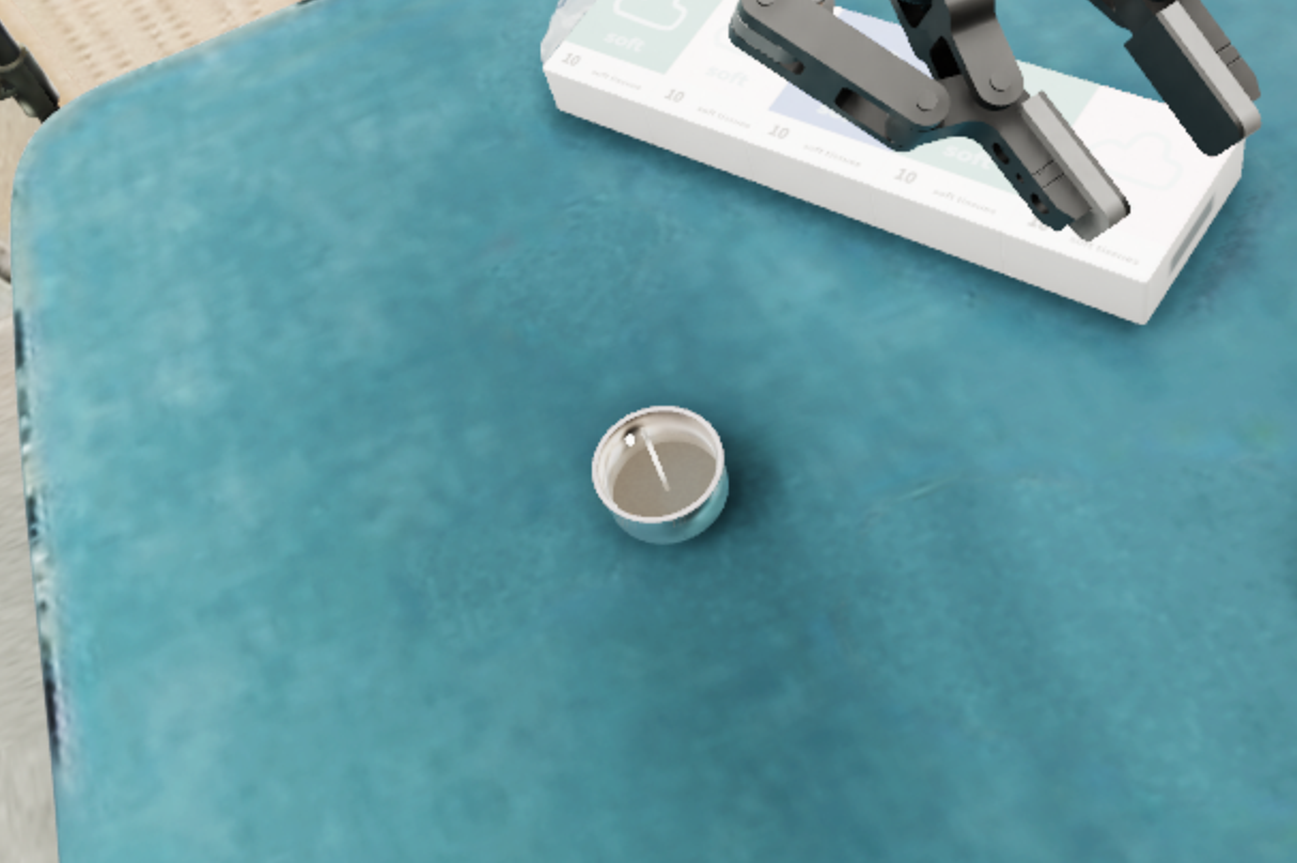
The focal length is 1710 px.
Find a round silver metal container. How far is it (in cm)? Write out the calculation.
Location: (652, 479)
Endpoints: (644, 410), (677, 542)
Apparent size = sqrt((677 - 644)^2 + (542 - 410)^2) = 136 px
Real size ≈ 5.3 cm
Depth = focal length * real size / apparent size = 1710 * 5.3 / 136 = 66.6 cm
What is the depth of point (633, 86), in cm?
74.7
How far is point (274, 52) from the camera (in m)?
0.877
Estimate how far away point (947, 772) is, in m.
0.580
